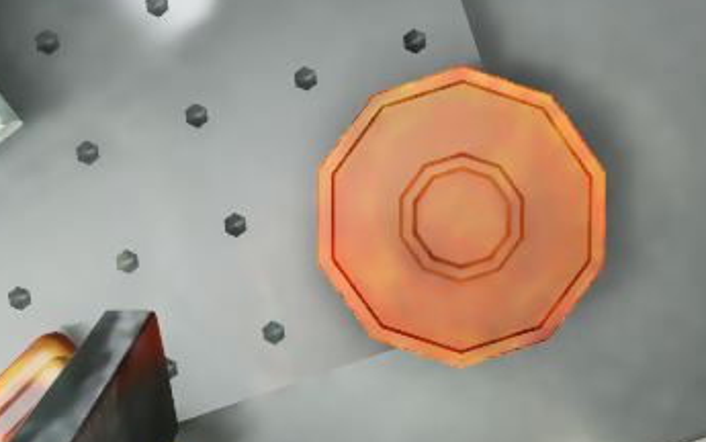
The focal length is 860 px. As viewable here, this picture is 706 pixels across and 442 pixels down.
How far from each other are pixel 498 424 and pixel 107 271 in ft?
0.32

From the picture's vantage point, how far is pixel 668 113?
0.20 meters

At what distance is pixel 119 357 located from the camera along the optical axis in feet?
0.36

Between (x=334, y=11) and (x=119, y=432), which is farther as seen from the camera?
(x=334, y=11)

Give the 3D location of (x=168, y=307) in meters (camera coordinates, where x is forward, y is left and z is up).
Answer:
(0.198, 0.040, -0.020)

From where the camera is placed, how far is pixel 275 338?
196mm

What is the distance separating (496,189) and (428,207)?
0.59 inches

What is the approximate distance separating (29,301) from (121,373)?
0.339 feet

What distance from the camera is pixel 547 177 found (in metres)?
0.18

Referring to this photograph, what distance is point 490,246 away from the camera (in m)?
0.18

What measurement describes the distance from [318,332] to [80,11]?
87 millimetres

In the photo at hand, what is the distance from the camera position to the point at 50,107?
0.657 feet

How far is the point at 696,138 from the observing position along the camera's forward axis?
0.20m

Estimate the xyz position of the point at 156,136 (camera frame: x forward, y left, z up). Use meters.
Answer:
(0.198, 0.043, 0.019)

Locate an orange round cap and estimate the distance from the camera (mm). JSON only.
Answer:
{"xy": [488, 271], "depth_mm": 181}

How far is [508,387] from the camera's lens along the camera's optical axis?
7.95 inches

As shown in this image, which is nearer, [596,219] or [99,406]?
[99,406]
